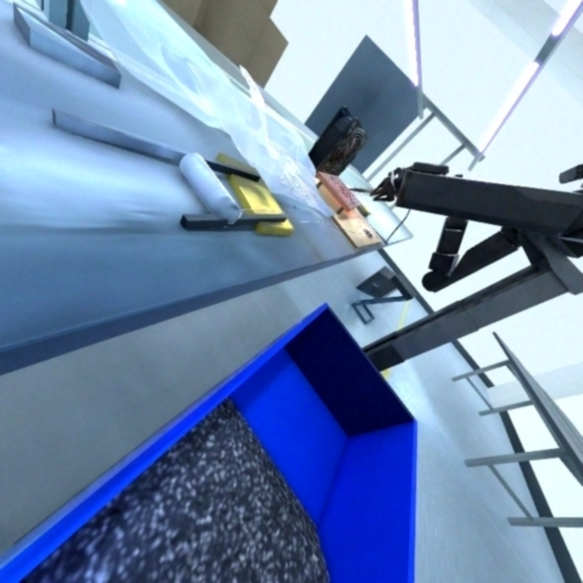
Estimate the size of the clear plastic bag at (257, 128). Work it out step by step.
True size: about 36.8 cm
Edge pixels: (219, 80), (328, 217)
Size in pixels = sqrt((328 - 219)^2 + (217 - 80)^2) = 175 px
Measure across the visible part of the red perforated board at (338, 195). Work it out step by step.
True size: about 15.1 cm
Edge pixels: (317, 172), (351, 210)
Size in pixels = sqrt((351 - 317)^2 + (210 - 172)^2) = 51 px
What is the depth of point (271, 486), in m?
0.411
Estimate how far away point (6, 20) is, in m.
0.236
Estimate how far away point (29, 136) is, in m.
0.178
